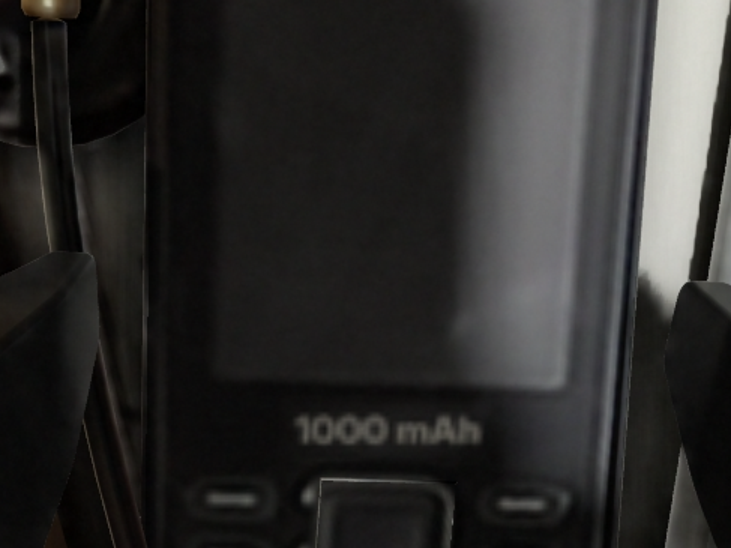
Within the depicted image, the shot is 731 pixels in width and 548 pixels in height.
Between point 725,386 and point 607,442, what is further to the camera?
point 607,442

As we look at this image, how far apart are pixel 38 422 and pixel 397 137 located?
1.85 inches

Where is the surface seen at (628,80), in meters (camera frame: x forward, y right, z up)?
(0.114, 0.027, 0.020)

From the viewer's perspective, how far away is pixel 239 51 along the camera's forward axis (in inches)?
4.32

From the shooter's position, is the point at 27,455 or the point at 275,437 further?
the point at 275,437

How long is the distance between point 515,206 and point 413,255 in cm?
1.2

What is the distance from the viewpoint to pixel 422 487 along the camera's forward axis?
0.118 m

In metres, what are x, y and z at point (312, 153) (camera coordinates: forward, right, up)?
(0.112, -0.006, 0.013)

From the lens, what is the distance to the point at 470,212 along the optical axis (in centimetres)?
11.4

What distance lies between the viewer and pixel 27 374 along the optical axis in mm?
86

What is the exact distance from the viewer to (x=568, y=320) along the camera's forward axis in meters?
0.117

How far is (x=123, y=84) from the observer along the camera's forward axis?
11.8 centimetres

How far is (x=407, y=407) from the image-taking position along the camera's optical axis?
11.7 centimetres

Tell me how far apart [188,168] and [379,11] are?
2.5cm

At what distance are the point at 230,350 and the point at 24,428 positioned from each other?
3.1cm

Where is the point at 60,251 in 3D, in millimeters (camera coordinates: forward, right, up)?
(105, -30, 2)

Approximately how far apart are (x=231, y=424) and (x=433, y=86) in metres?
0.042

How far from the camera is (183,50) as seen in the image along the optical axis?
0.109 metres

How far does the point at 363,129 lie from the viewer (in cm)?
11.2

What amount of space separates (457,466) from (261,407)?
0.074ft
